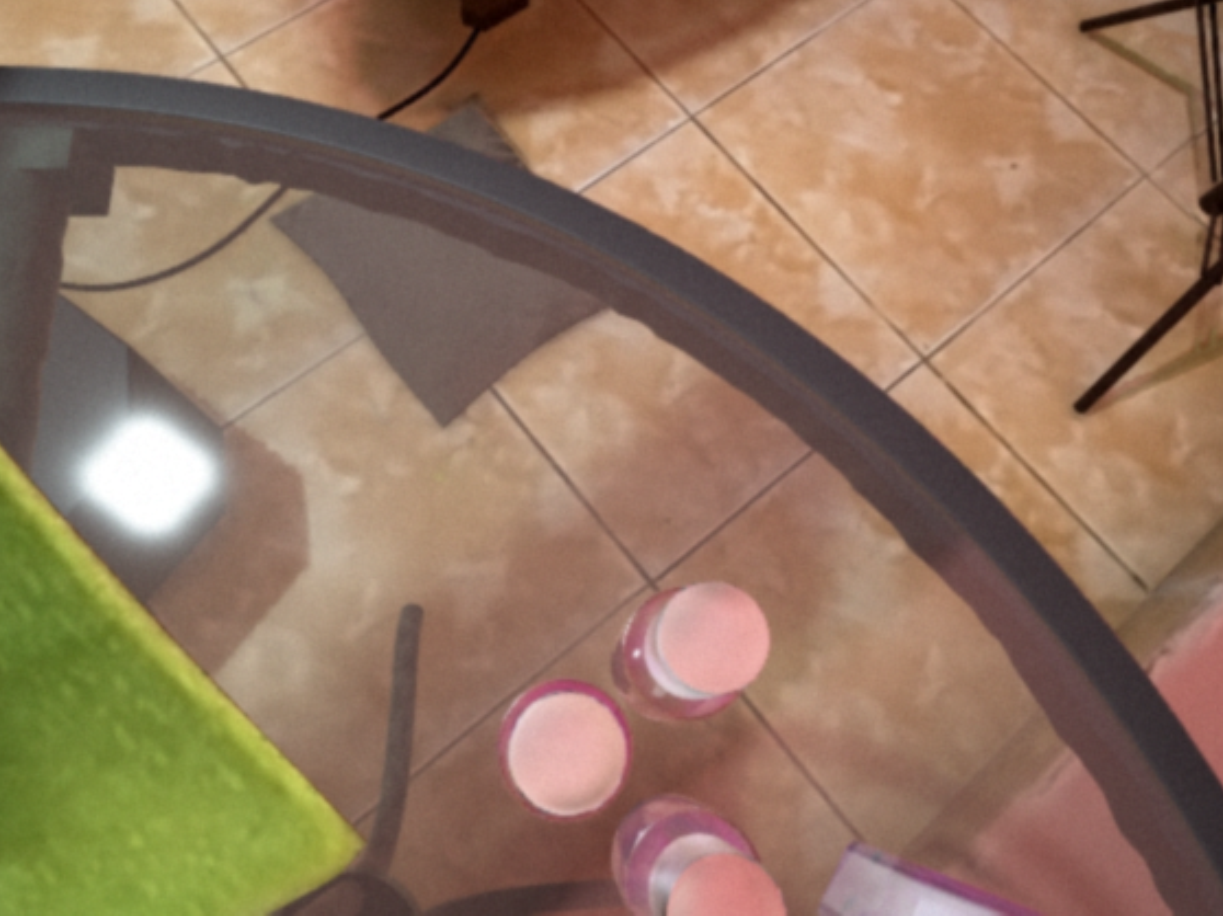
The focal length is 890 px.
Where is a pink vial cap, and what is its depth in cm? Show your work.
Pixel: (691, 656)
Endpoints: (706, 581), (706, 699)
Apparent size = 699 − 581 = 118 px
Real size ≈ 1.7 cm
Distance from the camera = focal length × real size ÷ apparent size = 890 × 1.7 ÷ 118 = 12.8 cm
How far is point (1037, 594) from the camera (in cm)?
19.9
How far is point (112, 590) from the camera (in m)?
0.188
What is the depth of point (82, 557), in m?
0.189
